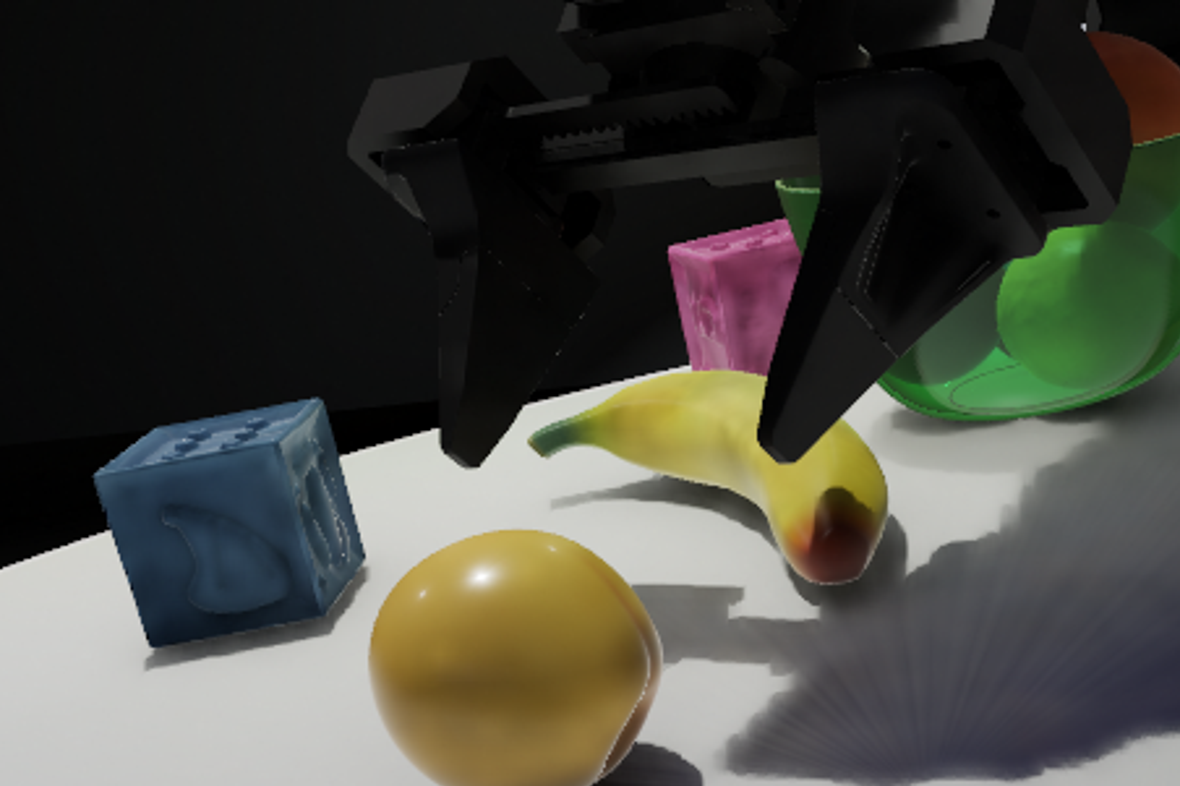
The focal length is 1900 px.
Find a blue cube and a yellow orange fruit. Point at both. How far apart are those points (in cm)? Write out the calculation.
Blue cube: pixel (246, 520), depth ≈ 54.1 cm
Yellow orange fruit: pixel (499, 675), depth ≈ 36.0 cm
Gap across the image ≈ 10.1 cm
Depth gap = 54.1 - 36.0 = 18.1 cm
Total distance = √(gap across the image² + depth gap²) = √(10.1² + 18.1²) = 20.7 cm
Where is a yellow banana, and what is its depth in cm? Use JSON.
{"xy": [664, 421], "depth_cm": 58.3}
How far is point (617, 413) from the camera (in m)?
0.600
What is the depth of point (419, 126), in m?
0.451
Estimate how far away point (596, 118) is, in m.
0.447
